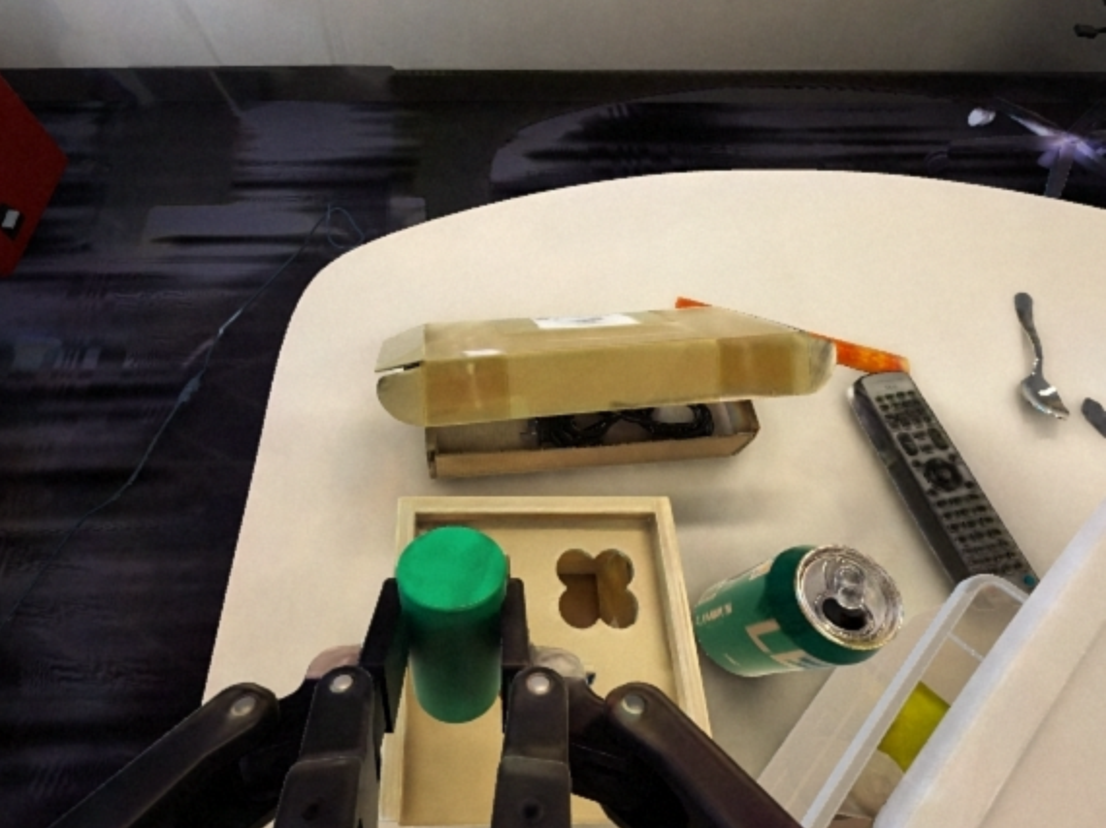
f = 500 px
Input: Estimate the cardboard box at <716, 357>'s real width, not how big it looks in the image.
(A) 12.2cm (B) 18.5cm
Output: (A)
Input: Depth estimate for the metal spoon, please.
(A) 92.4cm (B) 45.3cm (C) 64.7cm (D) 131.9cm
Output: (B)
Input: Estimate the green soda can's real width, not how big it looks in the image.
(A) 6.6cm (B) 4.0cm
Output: (A)
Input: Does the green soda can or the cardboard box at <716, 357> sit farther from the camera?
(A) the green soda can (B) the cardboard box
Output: (B)
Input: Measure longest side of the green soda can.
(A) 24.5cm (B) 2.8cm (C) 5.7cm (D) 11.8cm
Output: (D)
